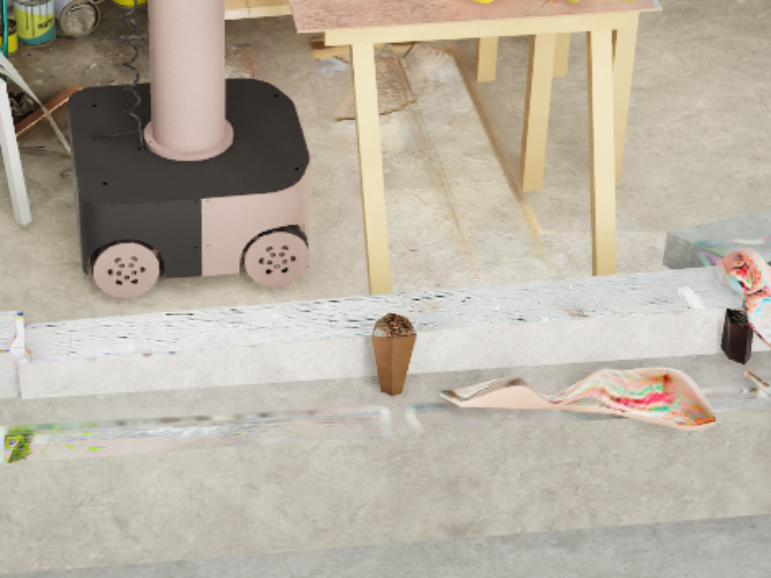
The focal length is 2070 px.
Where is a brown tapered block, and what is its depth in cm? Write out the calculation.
Position in the image: (386, 345)
Edge pixels: (380, 389), (399, 315)
Size in the image = sqrt((399 - 380)^2 + (389 - 315)^2) = 76 px
Physical size: about 13.2 cm
Depth = focal length * physical size / size in the image = 2070 * 13.2 / 76 = 359.5 cm
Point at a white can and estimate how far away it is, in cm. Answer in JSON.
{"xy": [87, 15], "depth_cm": 528.1}
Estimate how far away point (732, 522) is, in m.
3.539
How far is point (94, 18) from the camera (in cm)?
529.4
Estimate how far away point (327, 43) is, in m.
3.793
